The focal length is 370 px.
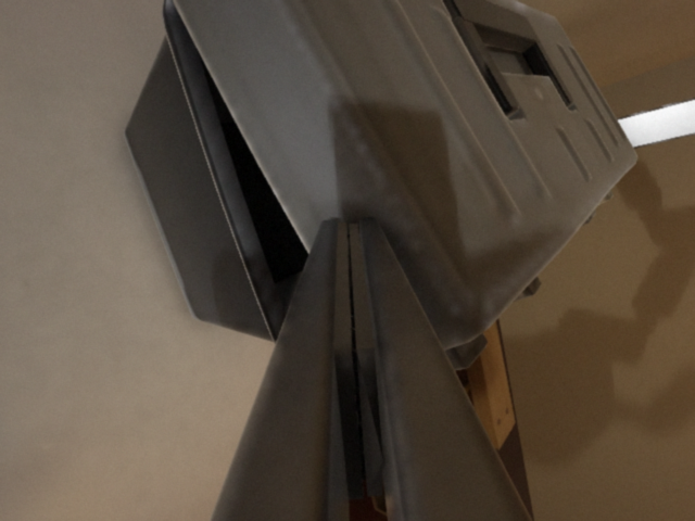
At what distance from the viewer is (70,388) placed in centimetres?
17.0

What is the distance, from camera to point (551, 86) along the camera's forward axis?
0.21 metres

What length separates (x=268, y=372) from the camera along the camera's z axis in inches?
1.45

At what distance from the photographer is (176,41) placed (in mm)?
111

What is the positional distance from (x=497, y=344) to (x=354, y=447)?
0.57 meters

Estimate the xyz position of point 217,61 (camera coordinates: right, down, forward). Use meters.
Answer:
(-0.035, -0.054, 0.101)

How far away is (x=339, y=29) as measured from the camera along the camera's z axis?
0.09m

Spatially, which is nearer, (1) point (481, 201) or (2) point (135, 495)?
(1) point (481, 201)

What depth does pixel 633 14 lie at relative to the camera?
0.79 metres

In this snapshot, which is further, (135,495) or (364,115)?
(135,495)

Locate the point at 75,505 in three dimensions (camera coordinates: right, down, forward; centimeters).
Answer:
(-12.4, 11.1, 16.9)

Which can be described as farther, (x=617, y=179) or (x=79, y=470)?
(x=617, y=179)

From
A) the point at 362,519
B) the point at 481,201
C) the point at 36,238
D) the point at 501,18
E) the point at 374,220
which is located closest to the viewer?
the point at 374,220

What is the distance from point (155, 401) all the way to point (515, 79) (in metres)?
0.24

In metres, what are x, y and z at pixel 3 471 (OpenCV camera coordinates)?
(-0.141, 0.087, 0.153)

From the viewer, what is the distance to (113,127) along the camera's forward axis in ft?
0.62

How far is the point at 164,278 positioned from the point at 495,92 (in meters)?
0.18

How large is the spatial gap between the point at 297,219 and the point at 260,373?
17.0 centimetres

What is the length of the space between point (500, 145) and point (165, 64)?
0.12m

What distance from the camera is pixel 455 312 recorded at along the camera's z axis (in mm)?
84

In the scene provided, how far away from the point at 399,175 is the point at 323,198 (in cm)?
2.0

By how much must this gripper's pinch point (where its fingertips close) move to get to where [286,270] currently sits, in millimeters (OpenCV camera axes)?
(-43, 5, 166)

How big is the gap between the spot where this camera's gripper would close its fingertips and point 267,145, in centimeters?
4.0

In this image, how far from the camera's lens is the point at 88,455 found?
17.4 cm

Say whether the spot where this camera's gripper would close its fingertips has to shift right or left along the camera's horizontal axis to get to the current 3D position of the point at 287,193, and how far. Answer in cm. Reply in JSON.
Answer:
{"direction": "left", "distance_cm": 1.7}

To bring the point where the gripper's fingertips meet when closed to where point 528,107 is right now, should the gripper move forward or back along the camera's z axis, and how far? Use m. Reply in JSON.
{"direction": "forward", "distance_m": 0.075}

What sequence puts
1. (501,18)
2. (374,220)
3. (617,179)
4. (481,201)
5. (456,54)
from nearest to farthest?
(374,220)
(481,201)
(456,54)
(501,18)
(617,179)
